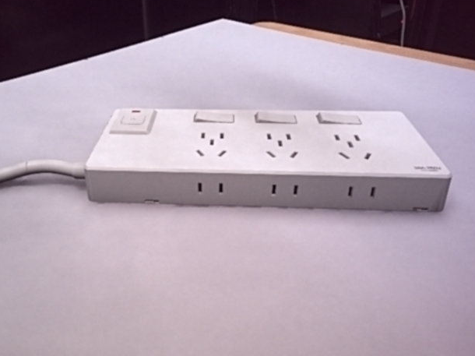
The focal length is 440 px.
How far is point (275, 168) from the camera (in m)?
0.26
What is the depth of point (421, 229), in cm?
24.9
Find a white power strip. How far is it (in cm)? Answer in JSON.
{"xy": [385, 178], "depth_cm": 25.3}
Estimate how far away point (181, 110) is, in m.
0.34
